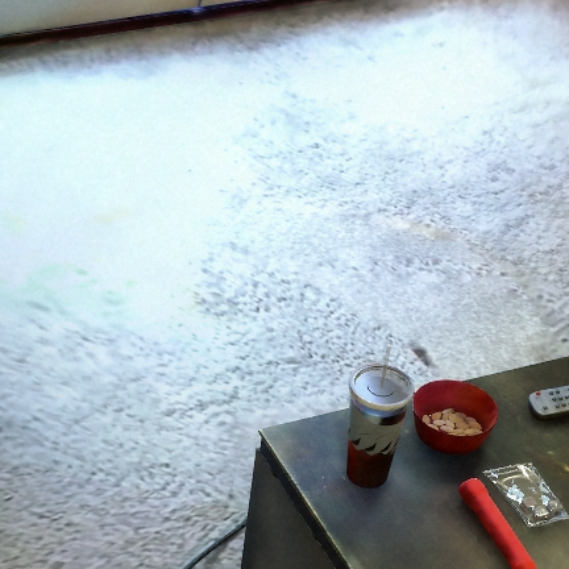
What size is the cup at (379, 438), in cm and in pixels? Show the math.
True size ≈ 16.9 cm
Edges: (379, 485), (381, 362)
Size in the image = √((381 − 379)² + (485 − 362)²) = 123 px
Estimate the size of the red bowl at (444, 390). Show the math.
True size ≈ 11.9 cm
Edges: (413, 416), (497, 416)
Size in the image = 497 − 413 = 84 px
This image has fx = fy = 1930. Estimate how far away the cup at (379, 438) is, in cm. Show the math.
Distance from the camera = focal length × true size ÷ size in the image = 1930 × 16.9 ÷ 123 = 265.2 cm
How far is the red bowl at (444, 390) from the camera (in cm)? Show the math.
Distance from the camera = focal length × true size ÷ size in the image = 1930 × 11.9 ÷ 84 = 273.4 cm
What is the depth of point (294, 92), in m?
4.06
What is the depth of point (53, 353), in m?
3.30
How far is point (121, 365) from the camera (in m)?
3.29
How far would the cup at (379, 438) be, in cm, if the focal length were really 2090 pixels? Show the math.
Distance from the camera = focal length × true size ÷ size in the image = 2090 × 16.9 ÷ 123 = 287.2 cm
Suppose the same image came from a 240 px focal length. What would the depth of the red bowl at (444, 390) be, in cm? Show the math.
Distance from the camera = focal length × true size ÷ size in the image = 240 × 11.9 ÷ 84 = 34.0 cm
